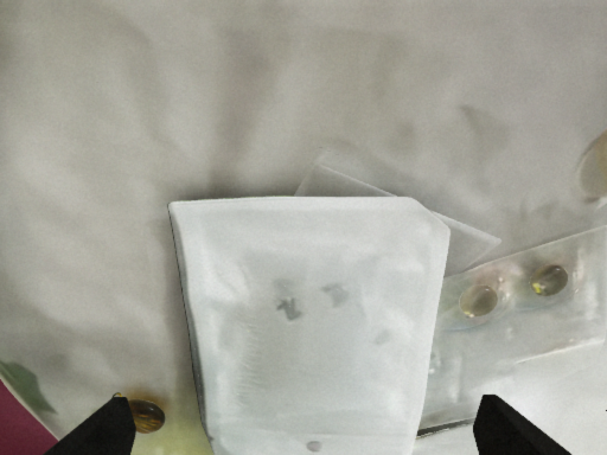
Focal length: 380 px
How far back from the lens is point (556,444)?
Answer: 2.8 inches
what is distance of the white pouch @ (328,308) to the camera
Answer: 4.4 inches
Depth to point (511,409), please.
Answer: 3.3 inches
Compare point (123,435) with point (145,424): which one is closer to the camera?
Answer: point (123,435)
What is the Euclidean distance between point (148,422) and point (102,444)?
Answer: 2.2 inches
closer one? point (148,422) / point (102,444)
Answer: point (102,444)
